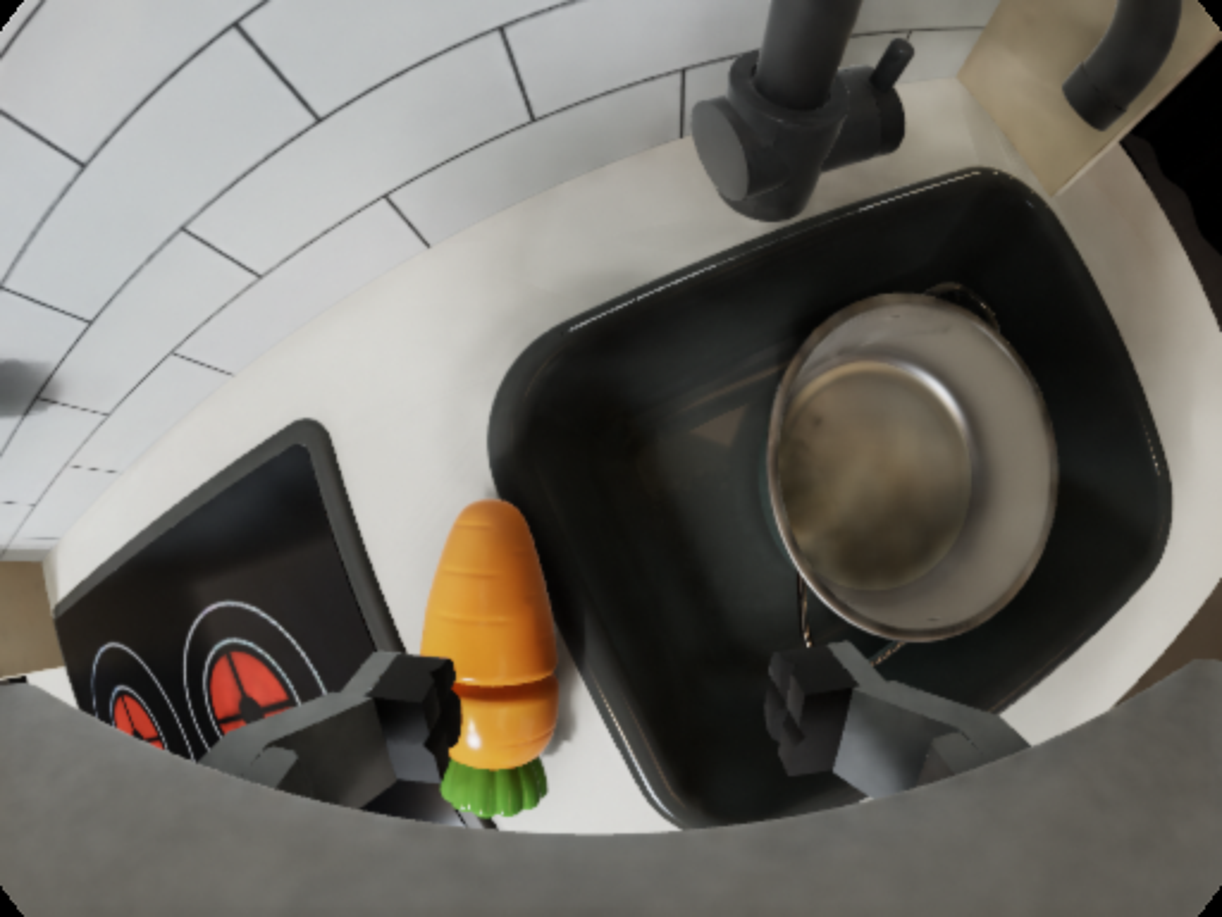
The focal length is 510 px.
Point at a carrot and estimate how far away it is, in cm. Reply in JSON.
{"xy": [502, 598], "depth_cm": 11.6}
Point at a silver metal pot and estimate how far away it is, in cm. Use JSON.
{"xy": [900, 521], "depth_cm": 19.4}
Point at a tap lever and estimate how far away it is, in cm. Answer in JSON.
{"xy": [879, 79], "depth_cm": 10.7}
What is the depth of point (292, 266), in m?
0.135
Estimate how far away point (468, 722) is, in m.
0.109
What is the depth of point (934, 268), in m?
0.194
